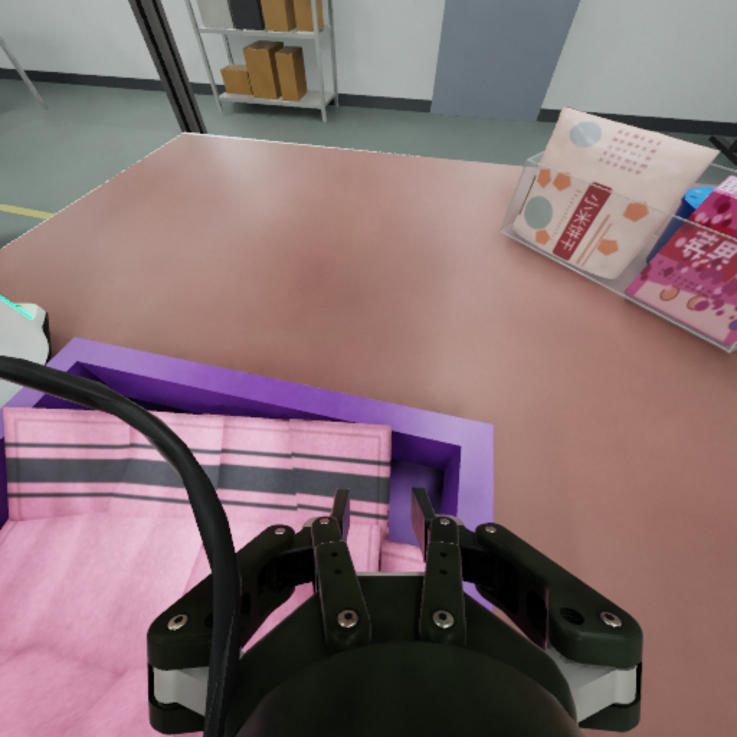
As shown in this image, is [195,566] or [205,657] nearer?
[205,657]

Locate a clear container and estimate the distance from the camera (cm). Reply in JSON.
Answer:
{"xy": [681, 261], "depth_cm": 33.0}

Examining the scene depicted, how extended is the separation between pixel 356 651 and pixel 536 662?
0.055 metres

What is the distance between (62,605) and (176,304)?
11.73 inches

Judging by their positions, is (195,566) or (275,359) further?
(275,359)

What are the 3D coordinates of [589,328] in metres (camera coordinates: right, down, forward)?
(0.260, -0.047, 0.361)

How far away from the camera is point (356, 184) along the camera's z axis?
1.842ft

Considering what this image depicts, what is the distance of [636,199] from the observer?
1.113 ft

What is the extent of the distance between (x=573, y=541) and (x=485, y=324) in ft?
0.742

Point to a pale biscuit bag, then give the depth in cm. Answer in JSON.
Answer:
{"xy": [600, 140], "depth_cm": 34.2}

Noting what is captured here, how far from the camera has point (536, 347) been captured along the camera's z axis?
345mm

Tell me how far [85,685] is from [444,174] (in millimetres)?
749

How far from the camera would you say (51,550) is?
0.713 ft

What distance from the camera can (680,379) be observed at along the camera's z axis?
0.321m

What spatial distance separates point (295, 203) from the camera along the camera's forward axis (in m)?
0.522

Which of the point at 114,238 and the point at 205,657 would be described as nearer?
the point at 205,657

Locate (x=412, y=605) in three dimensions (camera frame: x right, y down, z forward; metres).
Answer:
(0.013, 0.073, 0.094)

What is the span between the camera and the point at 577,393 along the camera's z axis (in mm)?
311

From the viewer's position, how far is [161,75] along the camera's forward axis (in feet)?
2.066
